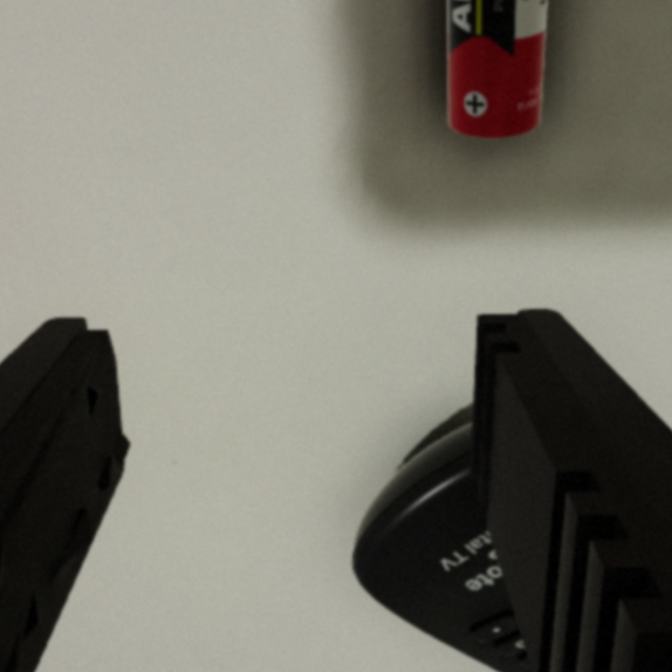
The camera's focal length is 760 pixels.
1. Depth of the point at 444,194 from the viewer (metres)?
0.131
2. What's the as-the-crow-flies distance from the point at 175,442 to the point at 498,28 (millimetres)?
103
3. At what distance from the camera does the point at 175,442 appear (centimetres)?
16.0
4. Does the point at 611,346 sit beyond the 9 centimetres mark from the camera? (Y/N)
Y
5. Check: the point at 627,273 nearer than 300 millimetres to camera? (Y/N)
Y
